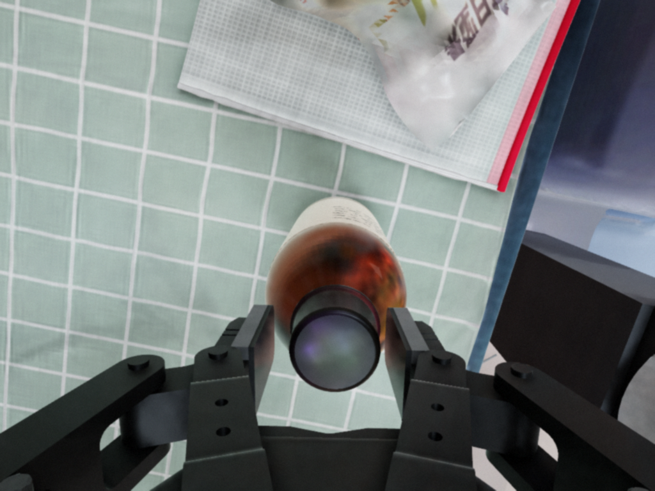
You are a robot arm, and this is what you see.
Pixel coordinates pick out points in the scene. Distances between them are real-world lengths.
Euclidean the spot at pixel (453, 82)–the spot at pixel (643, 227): 68 centimetres
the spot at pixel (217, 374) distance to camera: 10 centimetres
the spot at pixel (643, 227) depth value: 75 centimetres
